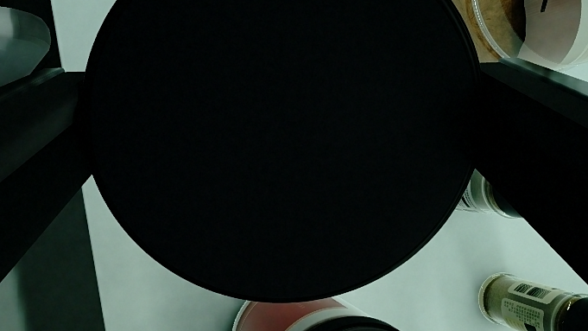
What offset, measured in the gripper's frame, separates the fingertips from the spice bottle at x=502, y=308? A rough figure will do.
right: 16 cm; down: 20 cm; forward: 17 cm

